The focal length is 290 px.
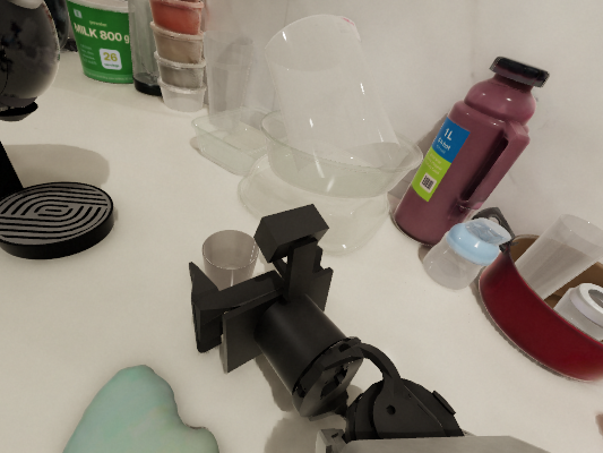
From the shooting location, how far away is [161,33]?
531 mm

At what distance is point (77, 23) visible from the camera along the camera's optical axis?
1.927 ft

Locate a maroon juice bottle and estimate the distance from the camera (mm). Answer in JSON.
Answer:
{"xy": [498, 124], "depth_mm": 334}

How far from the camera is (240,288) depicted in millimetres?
229

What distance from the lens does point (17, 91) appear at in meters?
0.22

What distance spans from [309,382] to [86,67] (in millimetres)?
790

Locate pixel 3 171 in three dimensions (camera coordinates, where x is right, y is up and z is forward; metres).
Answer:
(-0.316, 0.058, 0.320)

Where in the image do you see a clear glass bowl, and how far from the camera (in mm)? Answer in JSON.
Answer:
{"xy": [384, 178], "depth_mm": 371}

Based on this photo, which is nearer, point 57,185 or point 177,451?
point 177,451

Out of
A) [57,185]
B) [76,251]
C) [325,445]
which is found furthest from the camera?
[57,185]

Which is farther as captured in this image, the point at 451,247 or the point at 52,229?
the point at 451,247

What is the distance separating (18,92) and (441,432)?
36.2 cm

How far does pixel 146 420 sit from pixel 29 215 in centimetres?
25.7

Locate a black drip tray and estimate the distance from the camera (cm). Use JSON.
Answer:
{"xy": [32, 212], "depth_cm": 31.9}

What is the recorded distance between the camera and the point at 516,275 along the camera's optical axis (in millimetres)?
330

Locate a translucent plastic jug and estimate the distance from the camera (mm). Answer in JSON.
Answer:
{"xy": [326, 110], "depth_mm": 344}

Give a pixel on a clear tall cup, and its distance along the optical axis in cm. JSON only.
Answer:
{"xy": [573, 247], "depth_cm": 32.3}

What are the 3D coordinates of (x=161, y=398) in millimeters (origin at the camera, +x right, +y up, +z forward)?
(-103, -127, 217)

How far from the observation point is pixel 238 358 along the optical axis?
23.4 centimetres

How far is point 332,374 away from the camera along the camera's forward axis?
0.631ft

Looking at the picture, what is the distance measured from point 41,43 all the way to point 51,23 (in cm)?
2.5

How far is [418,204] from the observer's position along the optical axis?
17.12 inches
